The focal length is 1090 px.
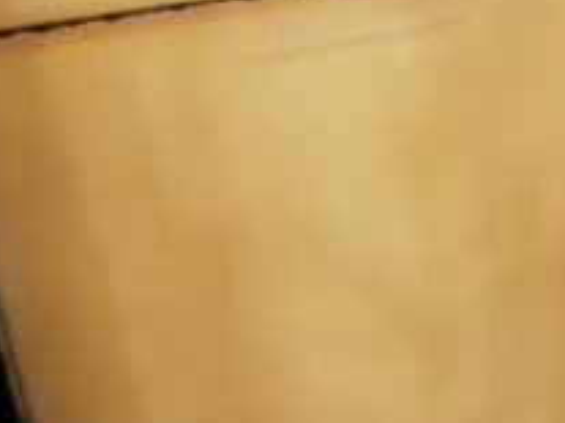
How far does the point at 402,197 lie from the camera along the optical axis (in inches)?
17.03

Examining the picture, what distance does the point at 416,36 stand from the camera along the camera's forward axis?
409mm

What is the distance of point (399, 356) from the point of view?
18.15 inches

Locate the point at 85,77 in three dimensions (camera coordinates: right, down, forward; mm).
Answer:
(-61, -42, 372)

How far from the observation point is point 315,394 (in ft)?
1.48

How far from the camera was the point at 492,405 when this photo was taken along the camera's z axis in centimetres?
49.2

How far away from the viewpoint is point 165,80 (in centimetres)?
38.1

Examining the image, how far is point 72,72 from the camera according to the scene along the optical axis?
369 mm

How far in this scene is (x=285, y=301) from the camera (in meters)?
0.43

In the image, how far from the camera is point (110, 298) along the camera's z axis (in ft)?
1.32

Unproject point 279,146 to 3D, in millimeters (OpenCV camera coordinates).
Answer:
(0, -23, 405)

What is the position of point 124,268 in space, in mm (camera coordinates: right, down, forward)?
(-54, 21, 401)
